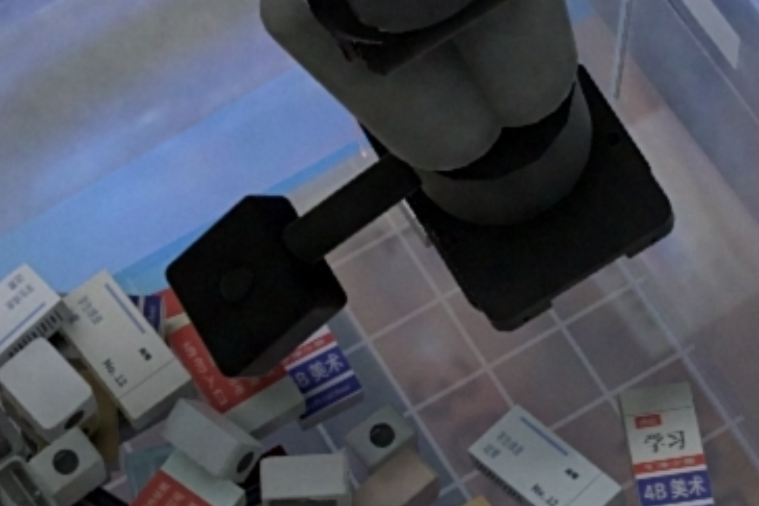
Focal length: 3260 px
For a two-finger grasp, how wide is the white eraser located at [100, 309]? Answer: 2.5 centimetres.
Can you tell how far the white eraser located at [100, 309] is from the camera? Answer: 106.2 centimetres.
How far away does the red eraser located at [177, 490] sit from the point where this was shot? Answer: 104.1 centimetres.
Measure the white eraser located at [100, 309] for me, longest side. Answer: 5.1 centimetres.
